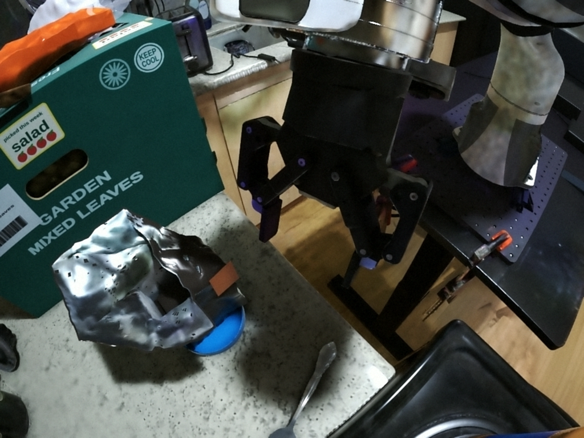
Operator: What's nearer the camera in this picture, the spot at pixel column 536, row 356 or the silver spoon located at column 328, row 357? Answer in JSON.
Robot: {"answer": "silver spoon located at column 328, row 357"}
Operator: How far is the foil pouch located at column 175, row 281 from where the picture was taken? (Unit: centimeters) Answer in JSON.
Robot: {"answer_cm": 30.7}
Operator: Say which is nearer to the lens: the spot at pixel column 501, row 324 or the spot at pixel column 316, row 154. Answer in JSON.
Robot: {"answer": "spot at pixel column 316, row 154"}
